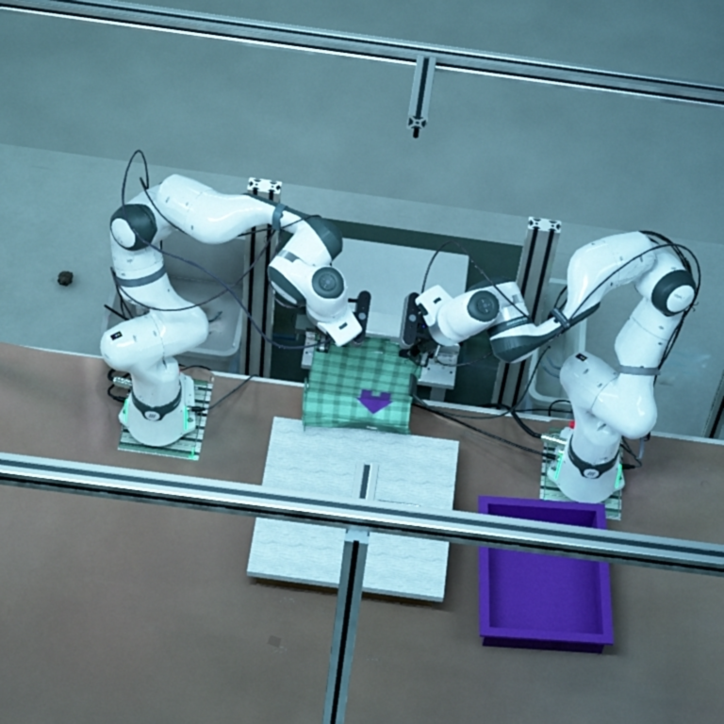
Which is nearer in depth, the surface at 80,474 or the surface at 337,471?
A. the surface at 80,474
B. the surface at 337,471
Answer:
A
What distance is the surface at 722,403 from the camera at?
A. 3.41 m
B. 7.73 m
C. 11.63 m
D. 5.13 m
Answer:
D
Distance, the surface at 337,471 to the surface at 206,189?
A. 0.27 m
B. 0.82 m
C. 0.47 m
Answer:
B
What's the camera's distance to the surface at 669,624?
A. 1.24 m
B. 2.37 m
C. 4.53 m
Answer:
C
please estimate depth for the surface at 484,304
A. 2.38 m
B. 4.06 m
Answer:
B
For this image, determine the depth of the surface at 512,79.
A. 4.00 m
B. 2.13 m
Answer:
A
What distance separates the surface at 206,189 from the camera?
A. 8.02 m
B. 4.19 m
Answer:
B
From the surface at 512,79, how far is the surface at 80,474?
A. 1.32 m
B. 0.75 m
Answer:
A
